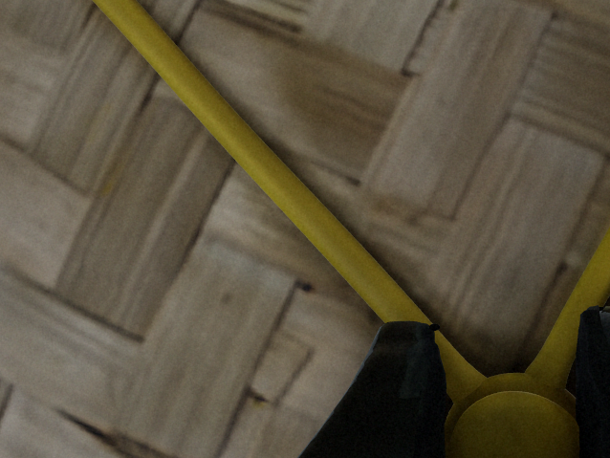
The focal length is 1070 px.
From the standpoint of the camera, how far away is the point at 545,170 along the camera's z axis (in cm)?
13.0

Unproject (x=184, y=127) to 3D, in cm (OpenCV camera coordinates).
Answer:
(-1.6, -1.3, 14.2)

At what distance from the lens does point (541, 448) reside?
0.364 feet

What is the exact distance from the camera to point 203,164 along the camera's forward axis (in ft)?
0.459

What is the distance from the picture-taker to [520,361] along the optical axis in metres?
0.127

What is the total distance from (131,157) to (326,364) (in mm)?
38

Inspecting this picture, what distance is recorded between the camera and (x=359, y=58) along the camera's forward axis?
137 mm

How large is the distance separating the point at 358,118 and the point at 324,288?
0.022 meters

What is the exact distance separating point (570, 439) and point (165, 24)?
0.250 ft

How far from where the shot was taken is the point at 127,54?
146mm

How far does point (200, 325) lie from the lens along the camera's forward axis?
0.136 metres

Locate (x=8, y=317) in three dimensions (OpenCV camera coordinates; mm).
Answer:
(-39, 12, 146)

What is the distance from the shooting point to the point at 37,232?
14.7cm

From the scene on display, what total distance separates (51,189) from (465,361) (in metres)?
0.060

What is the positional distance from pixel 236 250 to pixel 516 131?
38 millimetres

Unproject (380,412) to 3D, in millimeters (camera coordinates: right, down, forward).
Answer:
(7, 16, 95)

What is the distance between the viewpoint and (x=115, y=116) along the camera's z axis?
0.476ft
